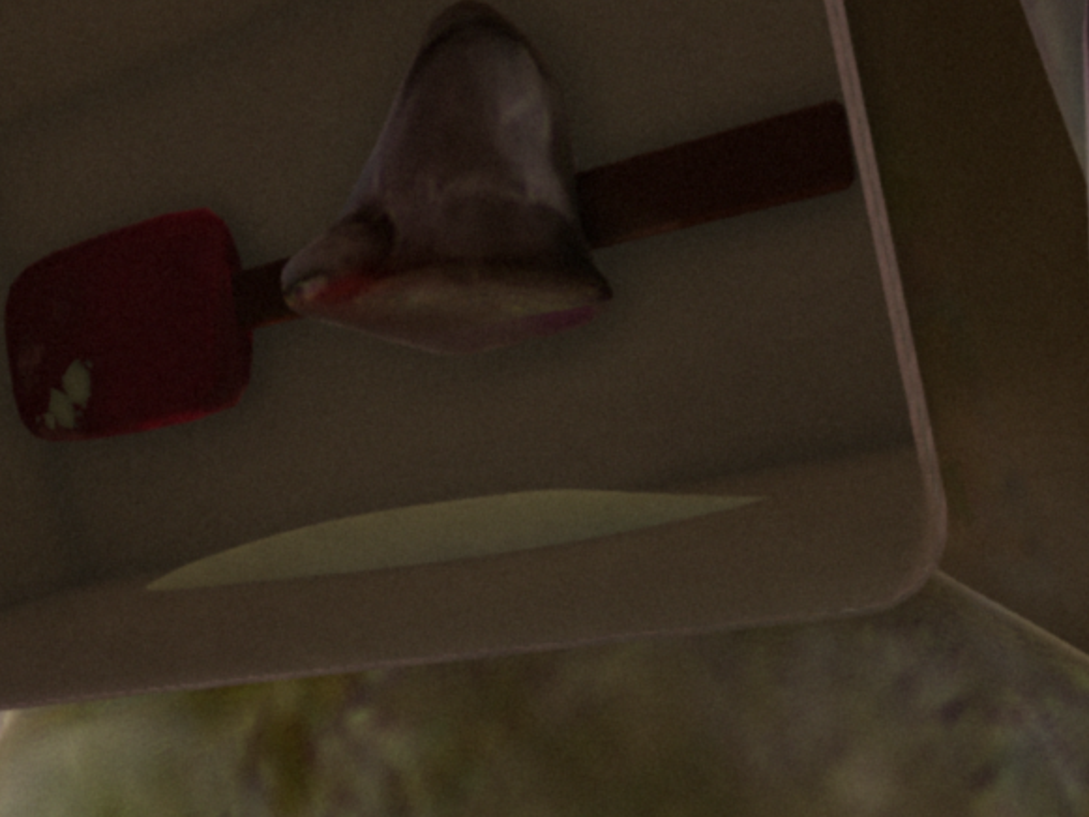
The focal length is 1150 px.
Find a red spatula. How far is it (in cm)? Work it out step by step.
Position in the image: (98, 349)
Edges: (133, 223), (173, 425)
Span in the image = √((173 - 133)² + (425 - 223)²) = 206 px
Real span ≈ 6.2 cm
Distance from the camera = focal length · real span / span in the image = 1150 · 6.2 / 206 = 34.6 cm
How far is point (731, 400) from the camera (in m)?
0.285
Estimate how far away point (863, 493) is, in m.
0.217
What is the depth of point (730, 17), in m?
0.273
